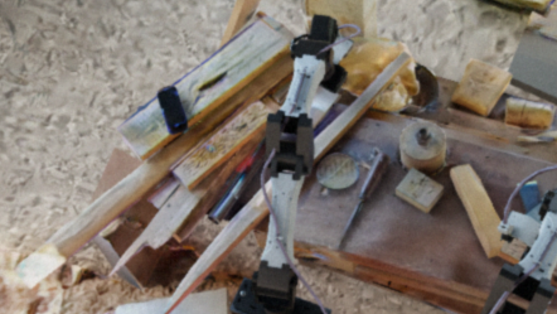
<question>Tell me the distance from the viewpoint to the long thin wooden strip near (202, 267). (Unit: m)</question>
<answer>2.09 m</answer>
<question>What is the distance between the long thin wooden strip near (202, 267) and the spot at pixel (333, 91), measured point to point, in m?</question>
<answer>0.51 m</answer>
<question>Measure the straight-line distance from the medium rough wooden plank near (243, 126) to the large rough wooden plank near (267, 46). (Unit: m)</question>
<answer>0.21 m</answer>
<question>For this image, determine the depth of the medium rough wooden plank near (243, 126). (Unit: m)</question>
<answer>2.20 m</answer>
